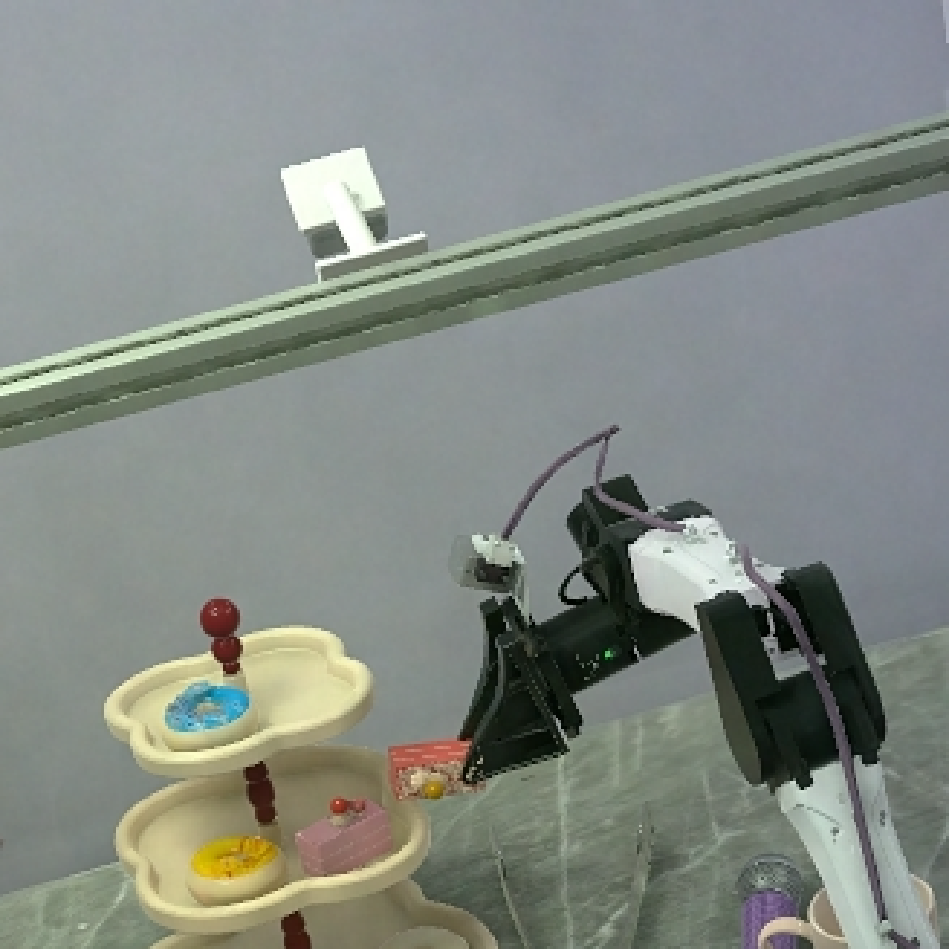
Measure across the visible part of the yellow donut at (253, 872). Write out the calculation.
Real size ~ 7.4 cm
Edge pixels: (185, 882), (285, 856)
Size in pixels = sqrt((285 - 185)**2 + (882 - 856)**2) = 103 px
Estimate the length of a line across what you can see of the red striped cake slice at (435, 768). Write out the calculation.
Real size ~ 5.4 cm
Edge pixels: (388, 775), (462, 765)
Size in pixels = sqrt((462 - 388)**2 + (775 - 765)**2) = 75 px
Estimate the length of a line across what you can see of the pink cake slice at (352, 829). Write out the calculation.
Real size ~ 7.1 cm
Edge pixels: (301, 857), (387, 811)
Size in pixels = sqrt((387 - 301)**2 + (857 - 811)**2) = 98 px
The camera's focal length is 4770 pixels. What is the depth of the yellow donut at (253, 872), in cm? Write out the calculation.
Distance from the camera = focal length * real size / size in pixels = 4770 * 7.4 / 103 = 342.7 cm
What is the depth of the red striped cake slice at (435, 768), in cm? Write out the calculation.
Distance from the camera = focal length * real size / size in pixels = 4770 * 5.4 / 75 = 343.4 cm
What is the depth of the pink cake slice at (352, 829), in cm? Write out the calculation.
Distance from the camera = focal length * real size / size in pixels = 4770 * 7.1 / 98 = 345.6 cm
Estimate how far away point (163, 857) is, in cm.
350.4
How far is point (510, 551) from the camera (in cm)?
335.4
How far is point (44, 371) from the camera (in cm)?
237.9
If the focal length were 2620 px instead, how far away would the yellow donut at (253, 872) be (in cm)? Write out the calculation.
Distance from the camera = focal length * real size / size in pixels = 2620 * 7.4 / 103 = 188.2 cm
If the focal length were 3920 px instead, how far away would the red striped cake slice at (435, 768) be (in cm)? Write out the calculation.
Distance from the camera = focal length * real size / size in pixels = 3920 * 5.4 / 75 = 282.2 cm
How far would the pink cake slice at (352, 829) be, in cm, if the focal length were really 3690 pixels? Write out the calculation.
Distance from the camera = focal length * real size / size in pixels = 3690 * 7.1 / 98 = 267.3 cm
